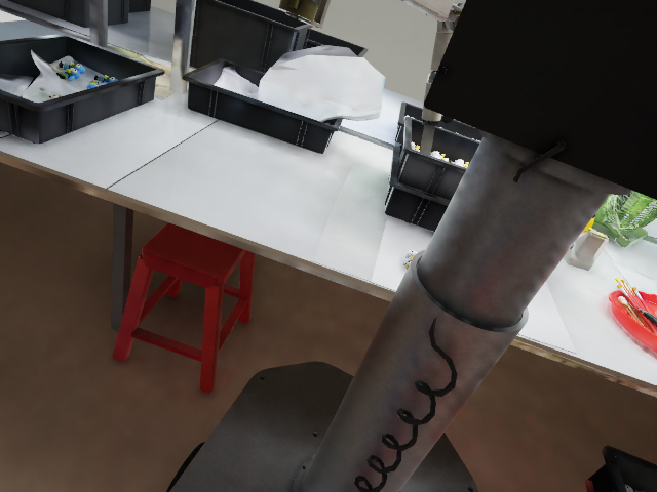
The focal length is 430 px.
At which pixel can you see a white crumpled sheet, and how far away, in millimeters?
(319,69), 1259 millimeters

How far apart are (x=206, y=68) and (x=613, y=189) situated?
3.975ft

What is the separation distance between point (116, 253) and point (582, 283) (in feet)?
4.22

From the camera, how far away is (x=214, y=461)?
85.0 cm

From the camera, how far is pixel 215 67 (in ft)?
4.48

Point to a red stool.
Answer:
[177,246]

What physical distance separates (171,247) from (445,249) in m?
0.92

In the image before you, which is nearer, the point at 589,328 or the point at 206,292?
the point at 589,328

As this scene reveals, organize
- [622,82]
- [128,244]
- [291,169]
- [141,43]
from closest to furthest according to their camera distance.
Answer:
[622,82] → [291,169] → [128,244] → [141,43]

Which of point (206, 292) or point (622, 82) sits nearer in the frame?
point (622, 82)

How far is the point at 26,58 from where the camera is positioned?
108.0cm

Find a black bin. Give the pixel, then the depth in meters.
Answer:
(217, 97), 1.208 meters

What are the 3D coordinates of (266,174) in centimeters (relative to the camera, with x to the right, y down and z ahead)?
(-15.1, -17.3, 105.0)

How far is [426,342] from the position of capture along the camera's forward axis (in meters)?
0.52

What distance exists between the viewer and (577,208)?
16.09 inches

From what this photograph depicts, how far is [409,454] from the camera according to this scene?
62.4 cm

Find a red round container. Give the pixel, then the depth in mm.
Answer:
[621,318], 942 mm

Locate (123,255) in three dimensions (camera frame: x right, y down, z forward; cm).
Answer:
(-61.4, 2.9, 129.5)

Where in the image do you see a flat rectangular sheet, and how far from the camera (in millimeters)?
(346, 223), 966 millimeters

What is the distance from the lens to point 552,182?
0.40m

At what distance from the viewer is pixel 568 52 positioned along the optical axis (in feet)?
1.10

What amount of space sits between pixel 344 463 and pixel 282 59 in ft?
3.71
